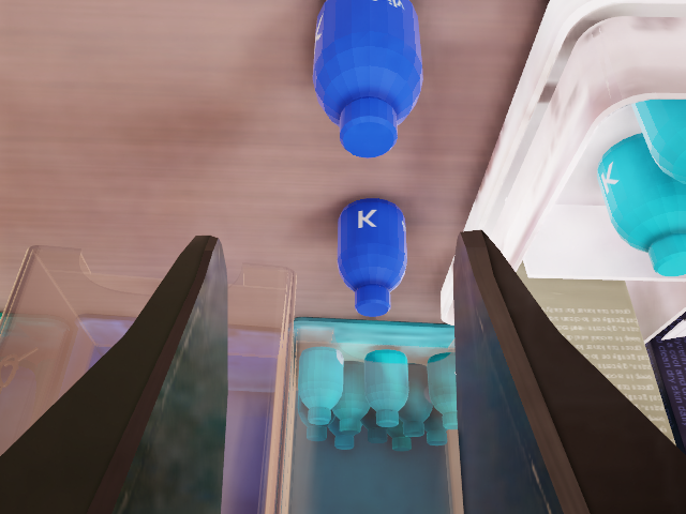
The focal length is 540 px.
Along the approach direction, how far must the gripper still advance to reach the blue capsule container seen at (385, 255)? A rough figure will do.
7cm
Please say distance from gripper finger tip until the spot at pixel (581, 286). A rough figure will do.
14cm
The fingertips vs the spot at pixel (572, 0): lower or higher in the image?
Lower
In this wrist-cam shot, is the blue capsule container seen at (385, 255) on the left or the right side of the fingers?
Right
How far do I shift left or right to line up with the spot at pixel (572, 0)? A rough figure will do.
Right 5cm
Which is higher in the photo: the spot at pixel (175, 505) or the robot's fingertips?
The robot's fingertips
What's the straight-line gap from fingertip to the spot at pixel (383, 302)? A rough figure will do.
8cm
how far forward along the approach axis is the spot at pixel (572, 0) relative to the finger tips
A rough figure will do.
5cm
